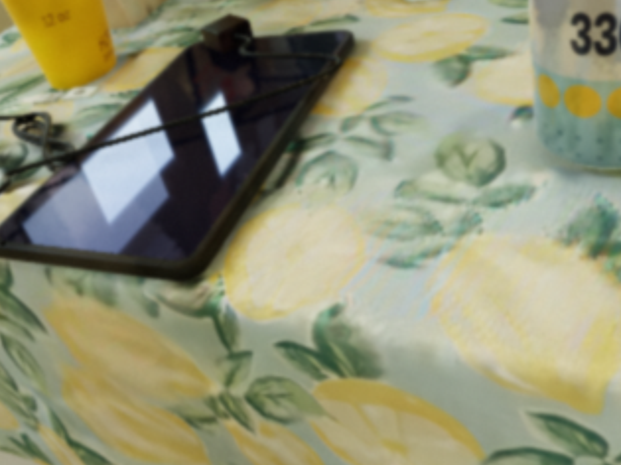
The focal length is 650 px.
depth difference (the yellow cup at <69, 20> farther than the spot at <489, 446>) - 221 millimetres
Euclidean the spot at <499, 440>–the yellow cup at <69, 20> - 430 millimetres
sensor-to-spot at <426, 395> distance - 271 millimetres
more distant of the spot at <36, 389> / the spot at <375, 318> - The spot at <36, 389>
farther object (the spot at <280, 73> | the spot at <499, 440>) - The spot at <280, 73>
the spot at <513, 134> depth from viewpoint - 349 millimetres
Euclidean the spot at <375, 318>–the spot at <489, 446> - 67 millimetres
